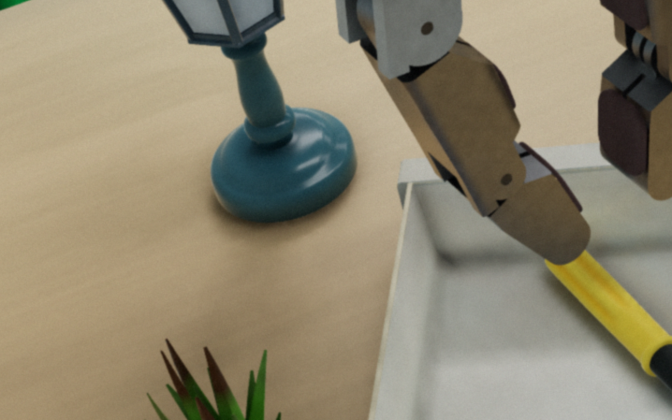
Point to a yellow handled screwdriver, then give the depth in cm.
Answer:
(596, 282), 91.9 cm

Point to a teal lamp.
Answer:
(312, 151)

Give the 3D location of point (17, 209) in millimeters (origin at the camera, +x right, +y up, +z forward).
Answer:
(-172, 0, 1102)

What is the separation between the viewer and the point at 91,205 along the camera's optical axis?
1.090m

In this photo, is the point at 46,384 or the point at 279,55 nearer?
the point at 46,384

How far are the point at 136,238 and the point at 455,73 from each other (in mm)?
391

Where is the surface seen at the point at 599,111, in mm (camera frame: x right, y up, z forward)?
(104, 39, 794)

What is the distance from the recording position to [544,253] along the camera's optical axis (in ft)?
2.541

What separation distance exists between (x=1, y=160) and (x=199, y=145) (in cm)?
11.6

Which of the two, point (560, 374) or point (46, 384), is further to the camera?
point (46, 384)

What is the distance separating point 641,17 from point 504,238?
0.802 feet

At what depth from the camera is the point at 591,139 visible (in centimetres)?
103.7

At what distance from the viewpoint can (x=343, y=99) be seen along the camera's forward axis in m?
1.108

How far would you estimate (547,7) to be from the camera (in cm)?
112.8

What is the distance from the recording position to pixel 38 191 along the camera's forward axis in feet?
3.639

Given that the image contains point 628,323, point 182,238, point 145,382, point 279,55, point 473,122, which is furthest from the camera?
point 279,55

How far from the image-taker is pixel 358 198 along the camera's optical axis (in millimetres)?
1044

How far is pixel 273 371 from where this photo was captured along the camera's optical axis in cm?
96.5

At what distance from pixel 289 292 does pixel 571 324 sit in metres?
0.152
